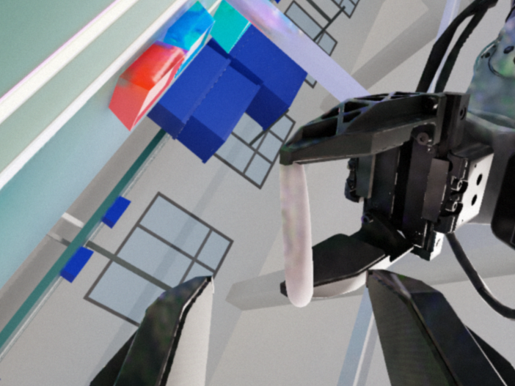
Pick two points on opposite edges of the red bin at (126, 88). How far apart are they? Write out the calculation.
Physical size ≈ 18.6 cm
Edges: (115, 115), (173, 45)
Size in pixels = √((173 - 115)² + (115 - 45)²) = 91 px
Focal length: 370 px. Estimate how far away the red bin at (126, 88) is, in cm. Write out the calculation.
Distance from the camera = focal length × physical size / size in pixels = 370 × 18.6 / 91 = 75.6 cm
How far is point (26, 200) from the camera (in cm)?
66.6
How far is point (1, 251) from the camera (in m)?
0.749
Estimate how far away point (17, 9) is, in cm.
29.9
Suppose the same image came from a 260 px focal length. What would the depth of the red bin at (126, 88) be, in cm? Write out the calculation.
Distance from the camera = focal length × physical size / size in pixels = 260 × 18.6 / 91 = 53.1 cm
